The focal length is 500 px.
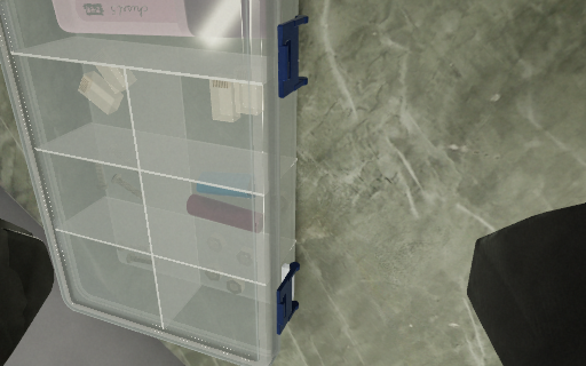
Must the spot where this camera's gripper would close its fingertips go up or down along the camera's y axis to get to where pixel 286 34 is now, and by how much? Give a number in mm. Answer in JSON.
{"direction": "up", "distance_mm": 62}

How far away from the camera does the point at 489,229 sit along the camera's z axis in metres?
0.223

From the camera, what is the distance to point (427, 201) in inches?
8.99

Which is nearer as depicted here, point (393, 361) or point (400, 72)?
point (400, 72)

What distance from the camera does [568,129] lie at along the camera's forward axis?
0.193m

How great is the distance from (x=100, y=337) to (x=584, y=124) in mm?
332

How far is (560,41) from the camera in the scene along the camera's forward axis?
0.595 feet

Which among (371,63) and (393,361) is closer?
(371,63)

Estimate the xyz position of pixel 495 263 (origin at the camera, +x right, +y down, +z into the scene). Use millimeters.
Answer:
(37, 15, 90)

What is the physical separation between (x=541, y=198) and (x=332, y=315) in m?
0.129

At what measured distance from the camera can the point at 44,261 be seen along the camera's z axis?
0.331 feet

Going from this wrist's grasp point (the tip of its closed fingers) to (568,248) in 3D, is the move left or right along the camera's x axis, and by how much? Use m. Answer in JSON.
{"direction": "right", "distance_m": 0.044}

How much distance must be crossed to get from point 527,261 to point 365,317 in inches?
8.00

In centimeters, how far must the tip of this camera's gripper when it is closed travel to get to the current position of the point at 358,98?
13.5

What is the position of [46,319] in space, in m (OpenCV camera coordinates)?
(-0.171, 0.095, 0.343)

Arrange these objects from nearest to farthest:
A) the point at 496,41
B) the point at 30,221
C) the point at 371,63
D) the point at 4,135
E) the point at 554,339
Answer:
the point at 554,339
the point at 496,41
the point at 371,63
the point at 4,135
the point at 30,221

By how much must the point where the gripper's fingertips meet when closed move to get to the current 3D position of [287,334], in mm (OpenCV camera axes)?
(4, 82, 203)

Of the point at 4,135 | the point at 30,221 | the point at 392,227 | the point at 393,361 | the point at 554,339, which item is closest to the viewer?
the point at 554,339

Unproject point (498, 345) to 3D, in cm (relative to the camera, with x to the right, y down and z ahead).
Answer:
(3.6, 2.9, 8.8)

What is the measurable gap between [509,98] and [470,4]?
40 mm

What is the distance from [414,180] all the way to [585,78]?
7.7cm

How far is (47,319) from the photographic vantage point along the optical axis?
0.344 m

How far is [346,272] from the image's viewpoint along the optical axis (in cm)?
26.3

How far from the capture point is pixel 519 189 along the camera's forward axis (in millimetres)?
210

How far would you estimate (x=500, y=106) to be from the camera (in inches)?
7.82

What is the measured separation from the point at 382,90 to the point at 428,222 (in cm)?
6.6

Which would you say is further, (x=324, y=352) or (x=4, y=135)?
(x=4, y=135)
